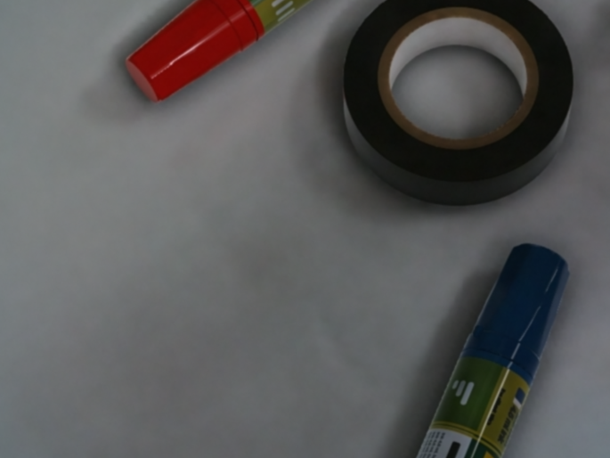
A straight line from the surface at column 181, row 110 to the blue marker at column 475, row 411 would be 12 centimeters long.
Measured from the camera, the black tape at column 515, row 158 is 54 centimeters away.
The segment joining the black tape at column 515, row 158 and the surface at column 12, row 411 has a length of 15 centimeters.
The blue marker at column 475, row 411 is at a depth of 50 centimeters.
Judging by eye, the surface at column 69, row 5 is 58 centimeters from the camera.
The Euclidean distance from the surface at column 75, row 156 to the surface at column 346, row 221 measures 8 centimeters.
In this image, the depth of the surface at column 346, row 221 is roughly 55 centimeters.
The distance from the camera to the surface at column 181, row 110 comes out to 56 centimeters.
